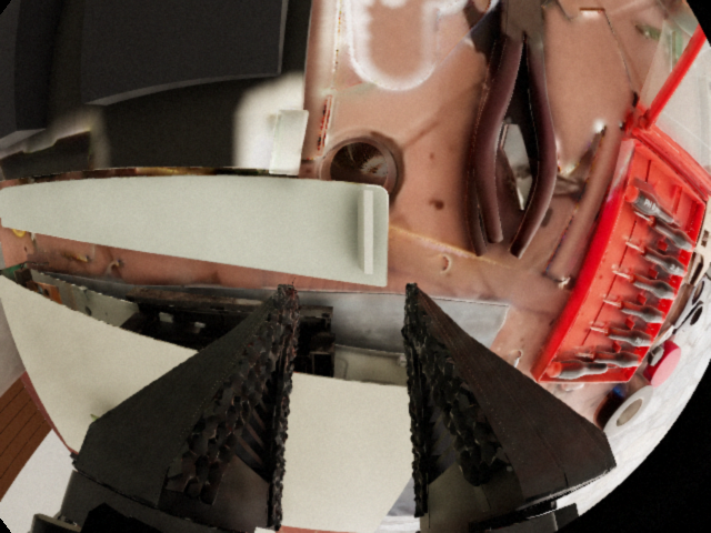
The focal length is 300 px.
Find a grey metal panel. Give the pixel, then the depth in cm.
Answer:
(199,225), 15.1 cm

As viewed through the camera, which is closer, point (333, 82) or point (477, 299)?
point (333, 82)

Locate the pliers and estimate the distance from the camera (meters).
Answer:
[503, 54], 0.114 meters

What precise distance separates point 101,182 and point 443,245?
21.7 centimetres

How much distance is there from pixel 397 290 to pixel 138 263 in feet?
0.55

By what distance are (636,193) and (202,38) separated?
0.848 feet

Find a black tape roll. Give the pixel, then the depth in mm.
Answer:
(612,416), 196 mm

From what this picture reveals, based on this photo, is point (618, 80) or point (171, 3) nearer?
point (171, 3)

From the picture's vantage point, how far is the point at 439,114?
134 millimetres

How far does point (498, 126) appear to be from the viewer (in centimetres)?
12.6

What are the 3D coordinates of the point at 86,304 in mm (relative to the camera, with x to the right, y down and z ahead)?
(-213, 30, 168)

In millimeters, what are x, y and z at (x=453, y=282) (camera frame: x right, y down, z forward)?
(57, 9, 167)

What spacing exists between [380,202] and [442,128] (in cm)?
5.1

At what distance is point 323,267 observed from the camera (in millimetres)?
160

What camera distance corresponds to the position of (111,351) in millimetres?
139

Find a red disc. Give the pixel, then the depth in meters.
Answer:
(653, 373), 0.190 meters

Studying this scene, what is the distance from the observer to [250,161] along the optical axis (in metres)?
0.14

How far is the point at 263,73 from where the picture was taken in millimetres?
114

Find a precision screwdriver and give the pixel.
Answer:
[672,264]

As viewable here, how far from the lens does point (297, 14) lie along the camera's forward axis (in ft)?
0.35

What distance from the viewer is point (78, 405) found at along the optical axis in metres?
0.16

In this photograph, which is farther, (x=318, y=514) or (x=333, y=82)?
(x=318, y=514)
